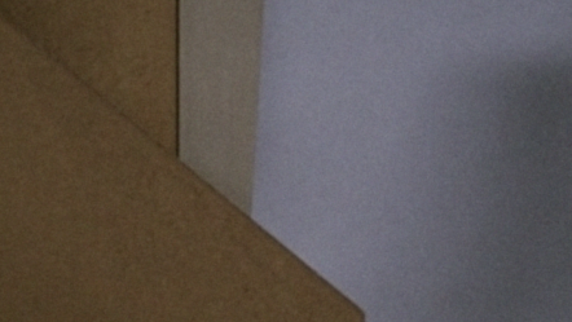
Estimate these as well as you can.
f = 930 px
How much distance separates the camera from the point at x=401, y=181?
approx. 31.2cm
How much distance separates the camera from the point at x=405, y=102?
approx. 29.2cm
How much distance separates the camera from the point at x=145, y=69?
approx. 21.8cm
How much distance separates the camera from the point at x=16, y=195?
approx. 16.0cm
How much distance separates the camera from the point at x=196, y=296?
approx. 17.1cm
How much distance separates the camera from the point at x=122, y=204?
approx. 16.5cm
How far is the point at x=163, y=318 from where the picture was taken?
approx. 17.1cm
